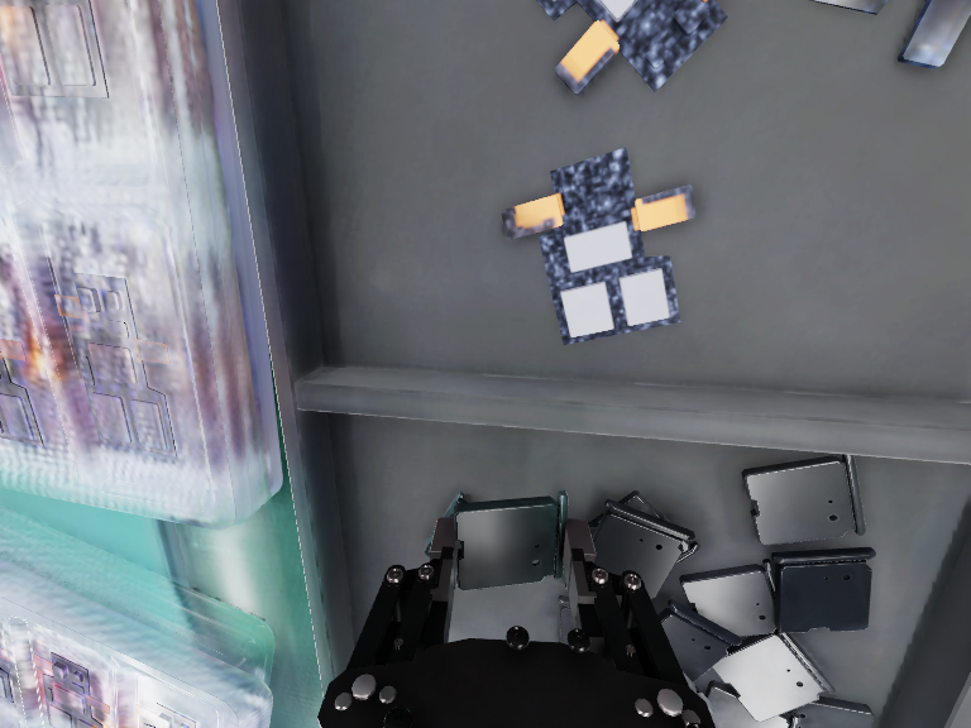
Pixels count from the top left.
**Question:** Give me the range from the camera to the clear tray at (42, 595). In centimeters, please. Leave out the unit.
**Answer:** 30.4

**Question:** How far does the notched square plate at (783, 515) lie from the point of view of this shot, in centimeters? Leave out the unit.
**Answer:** 19.6

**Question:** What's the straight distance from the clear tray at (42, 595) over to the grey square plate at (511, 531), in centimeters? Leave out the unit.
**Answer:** 35.0

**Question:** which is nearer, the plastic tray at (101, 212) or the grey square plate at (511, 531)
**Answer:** grey square plate

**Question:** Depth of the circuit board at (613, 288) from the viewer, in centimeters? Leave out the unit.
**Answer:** 18.5

